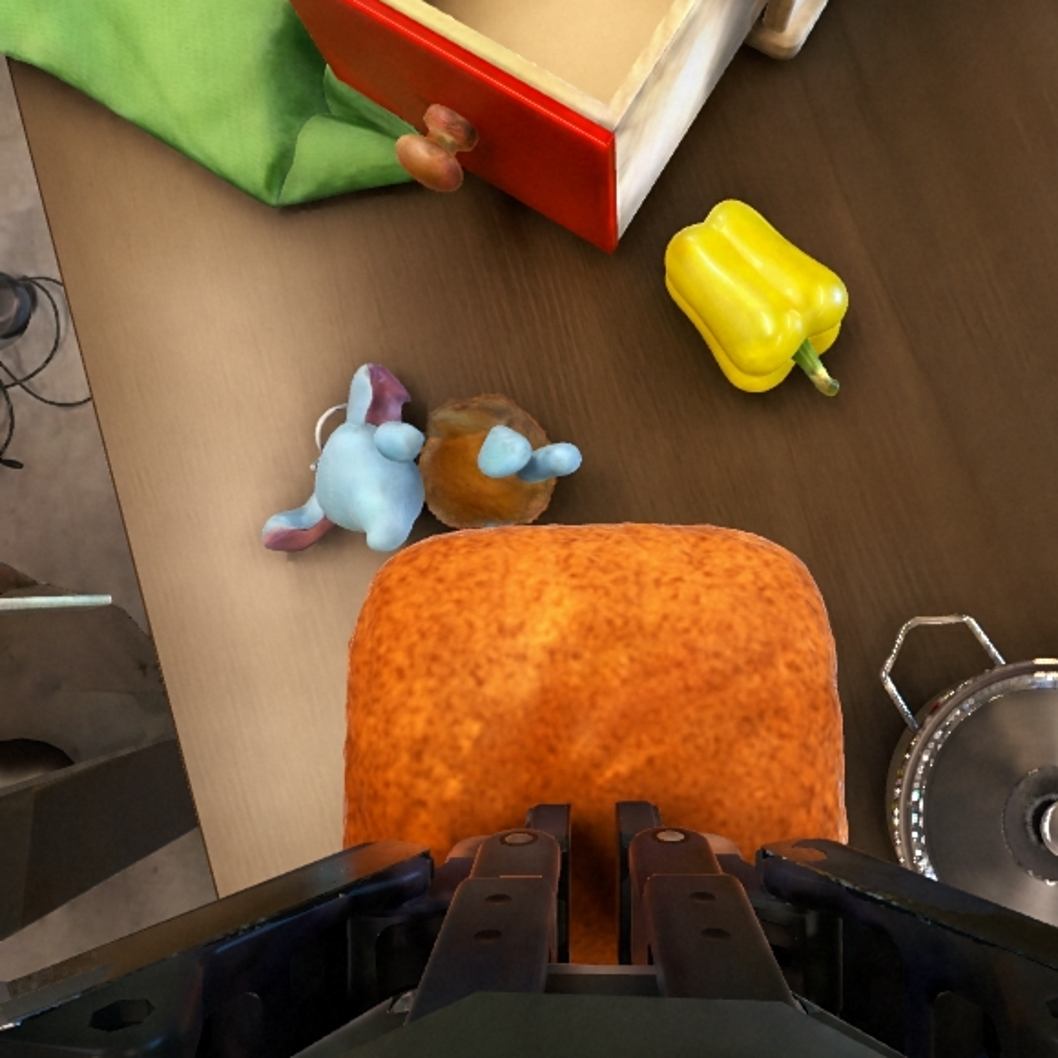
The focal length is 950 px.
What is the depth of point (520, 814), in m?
0.162
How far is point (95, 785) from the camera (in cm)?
63.5
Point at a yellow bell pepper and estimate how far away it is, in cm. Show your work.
Location: (750, 314)
Opposite edges: (705, 219), (831, 395)
Span in pixels = sqrt((831 - 705)^2 + (395 - 219)^2) = 216 px
True span: about 7.2 cm
Distance = focal length * true span / span in pixels = 950 * 7.2 / 216 = 31.7 cm
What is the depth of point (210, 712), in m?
0.327
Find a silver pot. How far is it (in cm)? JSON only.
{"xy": [1031, 666], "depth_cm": 29.7}
